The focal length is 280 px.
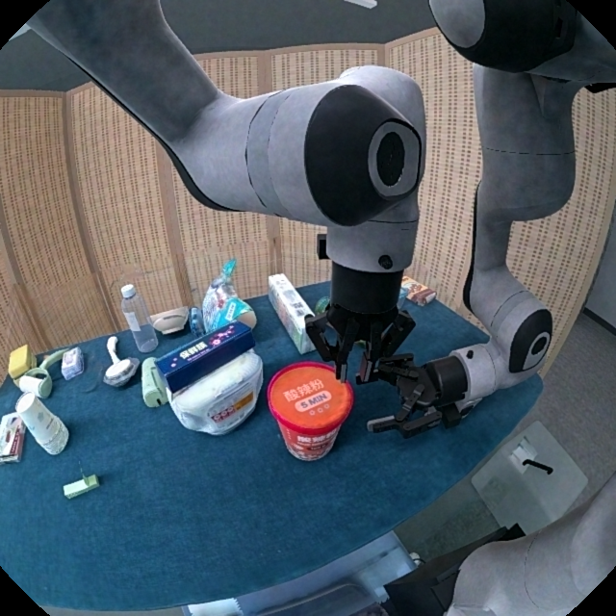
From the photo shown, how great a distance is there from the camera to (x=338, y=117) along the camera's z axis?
110 mm

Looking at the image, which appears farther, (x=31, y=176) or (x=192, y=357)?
(x=31, y=176)

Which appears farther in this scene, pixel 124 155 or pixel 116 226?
pixel 116 226

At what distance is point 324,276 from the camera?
1374 millimetres

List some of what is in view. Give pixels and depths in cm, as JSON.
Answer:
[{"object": "dark blue box", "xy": [212, 357], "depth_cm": 39.3}, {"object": "white long box", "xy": [282, 295], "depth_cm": 69.4}, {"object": "white plastic package", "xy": [222, 399], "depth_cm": 39.1}, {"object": "light green handled utensil", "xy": [39, 385], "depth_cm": 42.3}]

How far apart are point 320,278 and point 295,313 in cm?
78.0

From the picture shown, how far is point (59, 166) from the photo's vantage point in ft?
2.59

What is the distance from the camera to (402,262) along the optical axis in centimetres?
23.6

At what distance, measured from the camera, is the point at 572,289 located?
0.65m

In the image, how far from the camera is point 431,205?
34.31 inches

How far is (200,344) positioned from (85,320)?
3.898 feet

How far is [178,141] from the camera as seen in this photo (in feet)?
0.53

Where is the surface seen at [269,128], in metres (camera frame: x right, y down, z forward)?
(-0.021, -0.095, 0.125)

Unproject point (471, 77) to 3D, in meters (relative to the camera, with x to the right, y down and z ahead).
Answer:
(0.494, -0.697, 0.525)

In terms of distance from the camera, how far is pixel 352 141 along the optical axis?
115 millimetres

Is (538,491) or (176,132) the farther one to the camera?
(538,491)

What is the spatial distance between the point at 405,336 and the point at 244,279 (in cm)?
119.9

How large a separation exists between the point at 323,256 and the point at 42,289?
125.3 centimetres
